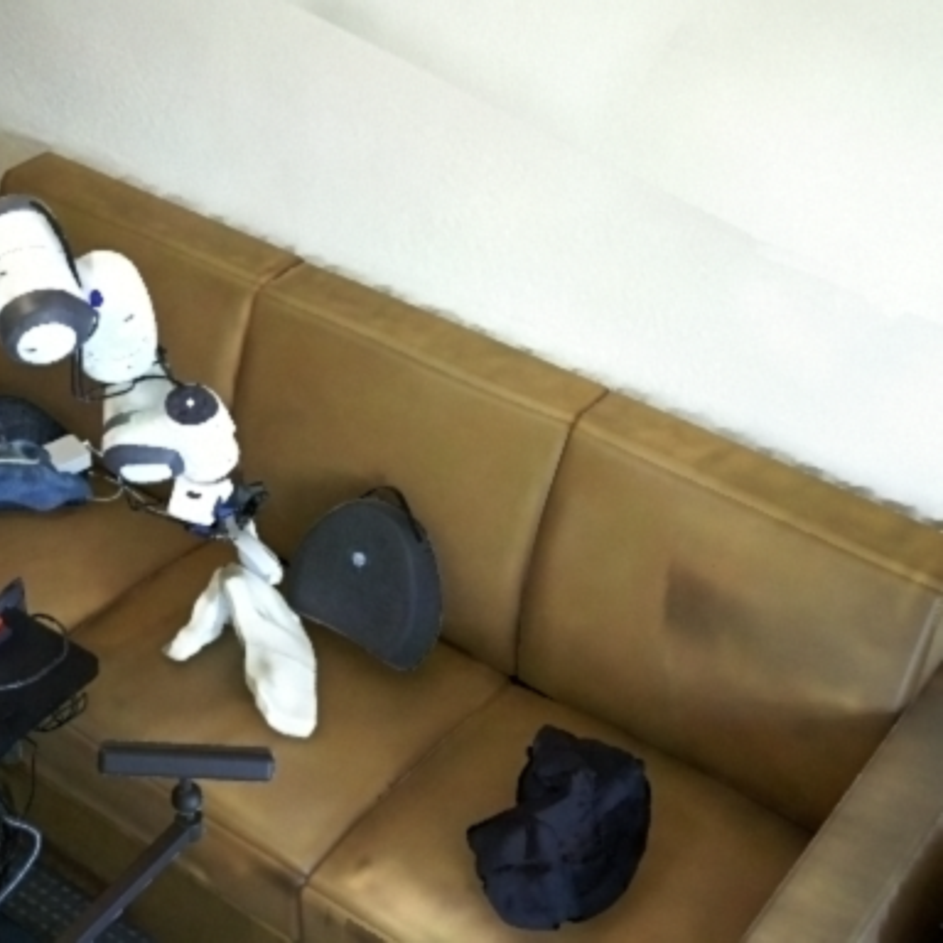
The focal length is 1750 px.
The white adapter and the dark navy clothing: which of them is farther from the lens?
The white adapter.
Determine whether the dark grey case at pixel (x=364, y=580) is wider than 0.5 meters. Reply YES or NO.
NO.
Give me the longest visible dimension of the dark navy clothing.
Approx. 0.28 meters.
